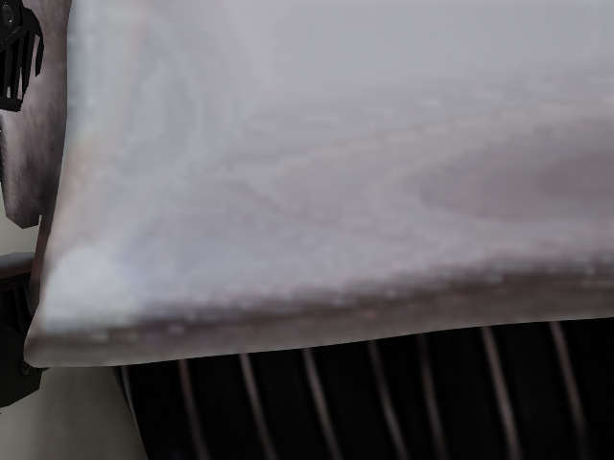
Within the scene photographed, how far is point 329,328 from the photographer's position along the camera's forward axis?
0.353 feet

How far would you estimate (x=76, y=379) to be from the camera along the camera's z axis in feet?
0.643

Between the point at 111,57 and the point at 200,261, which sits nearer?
the point at 200,261

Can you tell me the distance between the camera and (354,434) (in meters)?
0.148

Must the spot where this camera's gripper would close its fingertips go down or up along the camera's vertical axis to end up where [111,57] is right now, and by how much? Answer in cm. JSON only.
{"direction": "up", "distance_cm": 2.5}

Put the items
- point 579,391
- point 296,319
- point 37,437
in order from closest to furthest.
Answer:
point 296,319
point 579,391
point 37,437

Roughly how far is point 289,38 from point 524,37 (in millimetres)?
46

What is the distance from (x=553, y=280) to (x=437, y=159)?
2.8cm

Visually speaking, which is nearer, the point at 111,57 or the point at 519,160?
the point at 519,160

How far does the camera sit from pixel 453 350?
145mm

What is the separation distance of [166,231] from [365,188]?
1.39 inches

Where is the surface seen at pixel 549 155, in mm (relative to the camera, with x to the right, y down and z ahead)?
(41, -13, 113)

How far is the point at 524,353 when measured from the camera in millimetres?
143

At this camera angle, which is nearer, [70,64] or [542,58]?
[542,58]

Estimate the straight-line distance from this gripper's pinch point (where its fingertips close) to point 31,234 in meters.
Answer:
0.038

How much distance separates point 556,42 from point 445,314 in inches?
2.24

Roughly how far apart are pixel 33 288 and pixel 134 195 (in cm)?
4.8

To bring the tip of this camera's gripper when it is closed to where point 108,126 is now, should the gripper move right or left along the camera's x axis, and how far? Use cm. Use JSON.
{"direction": "right", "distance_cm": 3.6}

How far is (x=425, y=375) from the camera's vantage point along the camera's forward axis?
0.144 metres

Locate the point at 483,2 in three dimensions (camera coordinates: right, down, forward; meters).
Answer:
(0.035, -0.046, 0.133)

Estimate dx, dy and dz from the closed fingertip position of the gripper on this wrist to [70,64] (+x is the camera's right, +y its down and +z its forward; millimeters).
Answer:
(24, -25, -54)

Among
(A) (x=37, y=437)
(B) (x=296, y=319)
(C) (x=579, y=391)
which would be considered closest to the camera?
(B) (x=296, y=319)

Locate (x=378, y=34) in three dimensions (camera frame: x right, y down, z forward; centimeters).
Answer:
(1.4, -3.9, 13.2)

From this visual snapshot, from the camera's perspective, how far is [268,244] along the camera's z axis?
0.112 metres

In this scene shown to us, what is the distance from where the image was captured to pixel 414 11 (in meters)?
0.135

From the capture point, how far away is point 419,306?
10.7 centimetres

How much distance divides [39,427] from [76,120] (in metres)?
0.099
